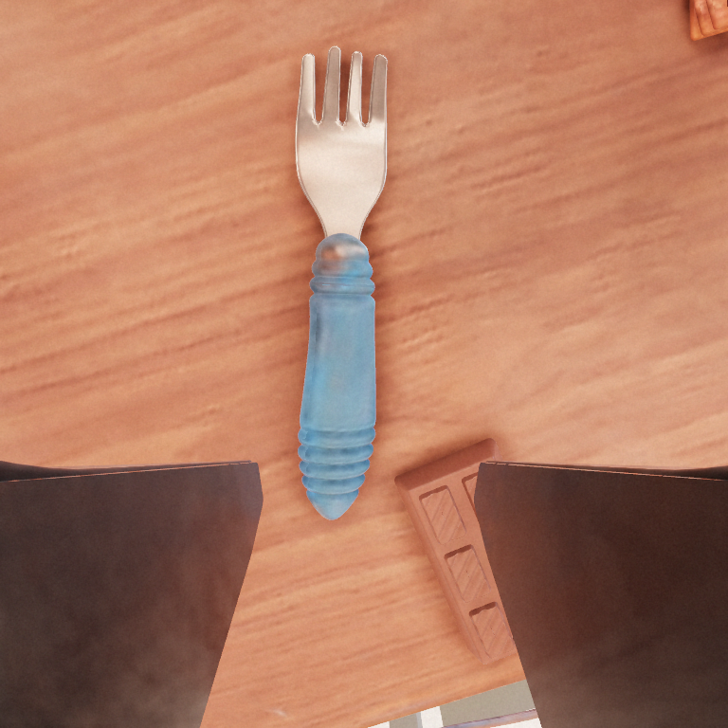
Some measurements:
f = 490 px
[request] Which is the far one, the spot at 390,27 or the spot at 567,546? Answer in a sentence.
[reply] That's the spot at 390,27.
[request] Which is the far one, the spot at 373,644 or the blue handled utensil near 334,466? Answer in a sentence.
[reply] That's the spot at 373,644.
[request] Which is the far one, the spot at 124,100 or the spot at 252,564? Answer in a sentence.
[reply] That's the spot at 252,564.
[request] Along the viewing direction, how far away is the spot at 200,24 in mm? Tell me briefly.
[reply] Estimated at 138 mm.
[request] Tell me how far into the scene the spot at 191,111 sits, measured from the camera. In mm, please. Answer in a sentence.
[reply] I'd say 141 mm.
